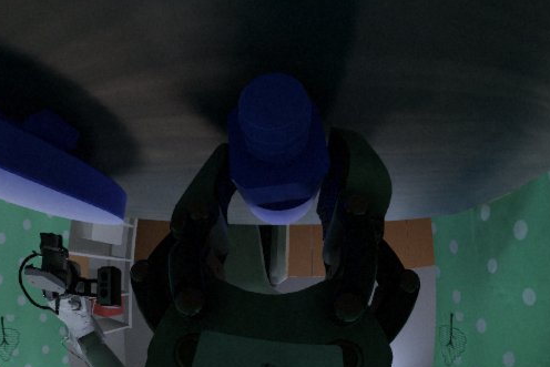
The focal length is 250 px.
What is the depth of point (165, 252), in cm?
8.6
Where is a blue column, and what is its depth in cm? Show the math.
Pixel: (268, 171)
Opposite edges: (229, 159), (324, 137)
Size in the image = √((324 - 229)² + (159 - 137)²) = 98 px
Actual size ≈ 3.5 cm
Depth = focal length · actual size / size in the image = 250 · 3.5 / 98 = 8.9 cm
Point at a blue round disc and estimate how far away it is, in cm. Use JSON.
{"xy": [37, 175], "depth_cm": 6.9}
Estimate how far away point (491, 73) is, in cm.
7.1
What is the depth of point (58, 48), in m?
0.063
